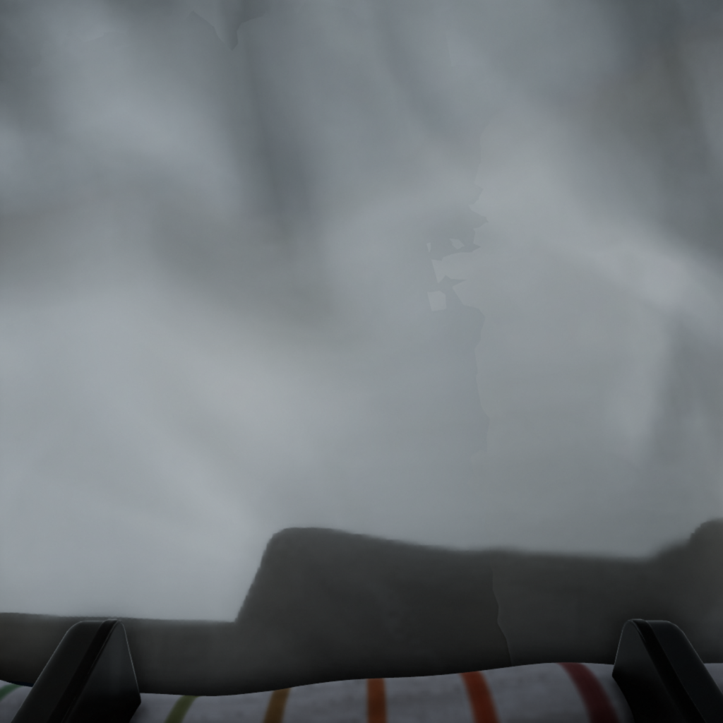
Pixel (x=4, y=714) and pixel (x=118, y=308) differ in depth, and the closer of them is pixel (x=4, y=714).
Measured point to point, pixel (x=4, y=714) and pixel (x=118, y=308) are 6.9 centimetres apart.
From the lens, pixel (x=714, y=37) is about 11.0 centimetres away.
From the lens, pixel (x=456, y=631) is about 9.6 centimetres away.
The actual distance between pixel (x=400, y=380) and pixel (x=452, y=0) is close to 8.3 centimetres.
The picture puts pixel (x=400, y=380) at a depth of 10.1 centimetres.
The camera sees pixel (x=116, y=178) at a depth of 11.8 centimetres.
